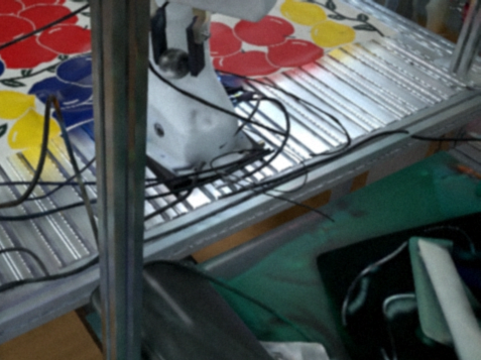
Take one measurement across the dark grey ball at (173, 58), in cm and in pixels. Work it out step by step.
True size ≈ 3.0 cm
Edges: (173, 48), (173, 78)
Size in pixels = 78 − 48 = 30 px
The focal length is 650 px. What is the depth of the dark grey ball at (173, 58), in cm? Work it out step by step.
Distance = focal length × true size ÷ size in pixels = 650 × 3.0 ÷ 30 = 65.0 cm
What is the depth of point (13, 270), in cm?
83.4
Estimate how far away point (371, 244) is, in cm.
92.7
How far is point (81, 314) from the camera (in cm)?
178.4
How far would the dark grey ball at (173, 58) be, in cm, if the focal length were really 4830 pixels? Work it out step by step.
Distance = focal length × true size ÷ size in pixels = 4830 × 3.0 ÷ 30 = 483.0 cm
